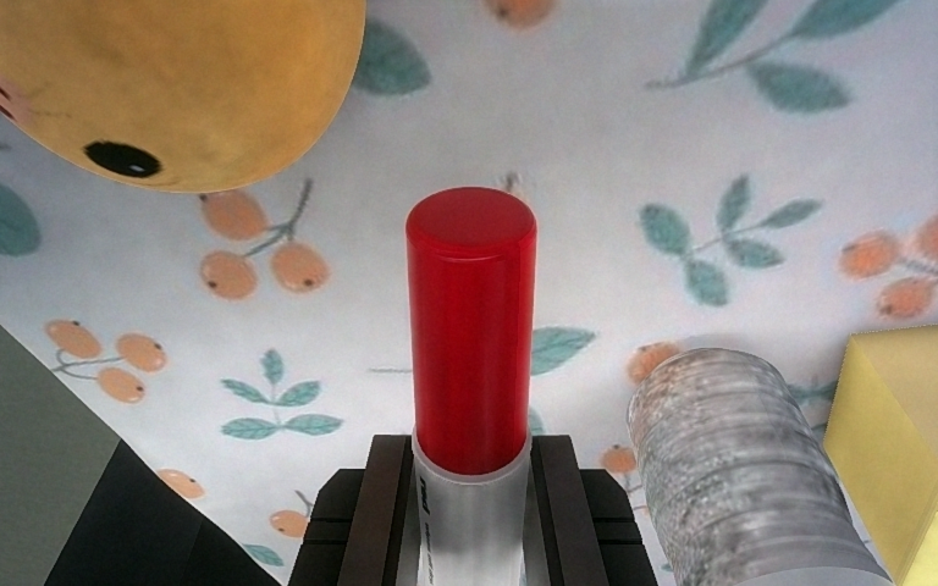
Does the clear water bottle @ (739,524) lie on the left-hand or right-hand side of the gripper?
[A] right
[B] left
[A] right
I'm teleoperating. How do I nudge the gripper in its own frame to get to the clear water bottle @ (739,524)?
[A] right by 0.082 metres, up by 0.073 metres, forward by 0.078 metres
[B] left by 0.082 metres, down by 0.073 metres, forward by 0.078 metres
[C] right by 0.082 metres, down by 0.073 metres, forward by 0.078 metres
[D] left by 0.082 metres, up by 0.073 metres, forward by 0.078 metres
[C] right by 0.082 metres, down by 0.073 metres, forward by 0.078 metres
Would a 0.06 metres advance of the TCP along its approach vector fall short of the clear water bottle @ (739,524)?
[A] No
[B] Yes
[B] Yes
